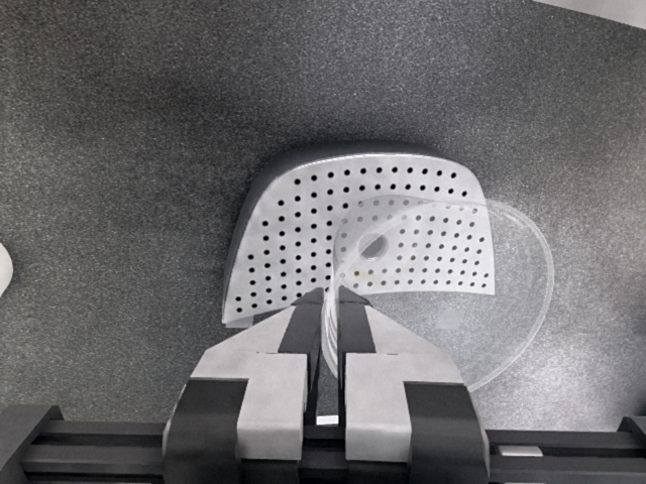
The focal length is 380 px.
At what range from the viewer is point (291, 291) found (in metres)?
0.235

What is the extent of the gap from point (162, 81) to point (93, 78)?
33 millimetres

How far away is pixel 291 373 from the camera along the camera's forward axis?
83 mm

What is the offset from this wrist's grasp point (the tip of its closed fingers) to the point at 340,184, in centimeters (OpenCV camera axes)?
(0.7, -5.4, 4.4)

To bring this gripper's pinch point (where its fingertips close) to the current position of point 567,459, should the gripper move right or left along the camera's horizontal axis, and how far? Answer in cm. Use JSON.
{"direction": "right", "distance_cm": 4.7}

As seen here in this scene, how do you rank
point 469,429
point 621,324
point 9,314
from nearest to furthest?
point 469,429 → point 9,314 → point 621,324

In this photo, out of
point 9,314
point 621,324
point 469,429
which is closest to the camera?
point 469,429

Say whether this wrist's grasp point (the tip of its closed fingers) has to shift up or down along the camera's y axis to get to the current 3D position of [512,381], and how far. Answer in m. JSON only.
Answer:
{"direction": "down", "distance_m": 0.112}

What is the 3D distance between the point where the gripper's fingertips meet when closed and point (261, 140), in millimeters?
108

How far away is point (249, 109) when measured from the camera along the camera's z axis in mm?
217

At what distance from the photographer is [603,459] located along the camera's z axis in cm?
7.8

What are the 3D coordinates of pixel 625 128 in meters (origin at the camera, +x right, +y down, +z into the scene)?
(0.215, -0.081, 0.272)

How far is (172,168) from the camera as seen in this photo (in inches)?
8.78

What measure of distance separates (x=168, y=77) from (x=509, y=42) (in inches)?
7.84

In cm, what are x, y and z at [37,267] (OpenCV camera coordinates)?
(-17.3, 1.6, 23.2)

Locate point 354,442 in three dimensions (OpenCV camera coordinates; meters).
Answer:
(0.006, 0.038, 0.072)

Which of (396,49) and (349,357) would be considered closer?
(349,357)

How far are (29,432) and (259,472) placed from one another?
50mm

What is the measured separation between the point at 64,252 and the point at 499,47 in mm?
291

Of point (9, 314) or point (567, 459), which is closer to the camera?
point (567, 459)

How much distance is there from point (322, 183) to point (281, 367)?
13.8cm

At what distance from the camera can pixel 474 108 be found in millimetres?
243

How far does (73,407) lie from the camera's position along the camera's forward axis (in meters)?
0.281

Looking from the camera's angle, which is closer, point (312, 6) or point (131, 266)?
point (312, 6)

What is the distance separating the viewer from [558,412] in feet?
1.327

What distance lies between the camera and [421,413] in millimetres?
74

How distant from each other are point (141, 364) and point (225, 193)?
14.5cm
